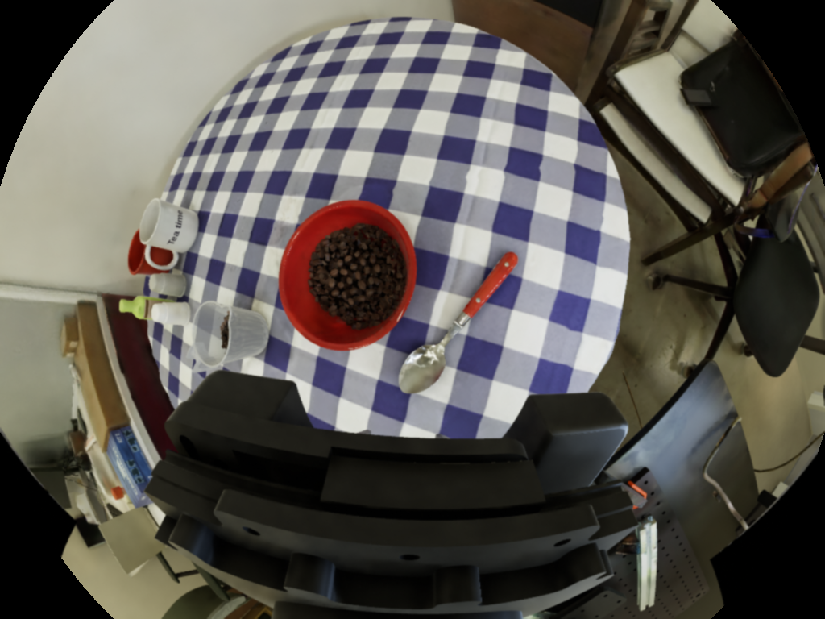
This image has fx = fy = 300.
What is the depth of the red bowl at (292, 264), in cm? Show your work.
Real size: about 16.2 cm
Edges: (347, 199), (347, 350)
Size in the image = 350 - 199 = 151 px
Depth = focal length * real size / size in the image = 300 * 16.2 / 151 = 32.2 cm
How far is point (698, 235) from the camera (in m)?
0.558
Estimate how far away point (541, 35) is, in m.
0.584
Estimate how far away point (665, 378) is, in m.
0.859
